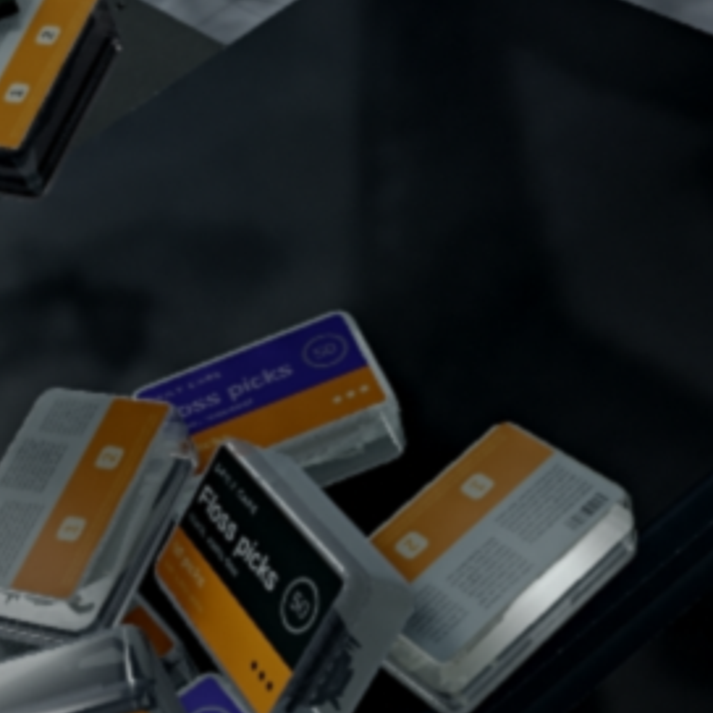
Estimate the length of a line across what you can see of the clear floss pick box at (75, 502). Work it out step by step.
True size ≈ 9.0 cm
Endpoints: (7, 639), (128, 398)
Apparent size = √((128 − 7)² + (639 − 398)²) = 270 px
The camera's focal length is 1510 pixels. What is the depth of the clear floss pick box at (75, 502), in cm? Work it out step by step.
Distance = focal length × true size / apparent size = 1510 × 9.0 / 270 = 50.3 cm
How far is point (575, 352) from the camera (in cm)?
55.0
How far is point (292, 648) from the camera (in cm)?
43.9
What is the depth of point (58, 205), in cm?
69.7
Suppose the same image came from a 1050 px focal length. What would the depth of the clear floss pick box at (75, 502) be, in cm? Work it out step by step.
Distance = focal length × true size / apparent size = 1050 × 9.0 / 270 = 35.0 cm
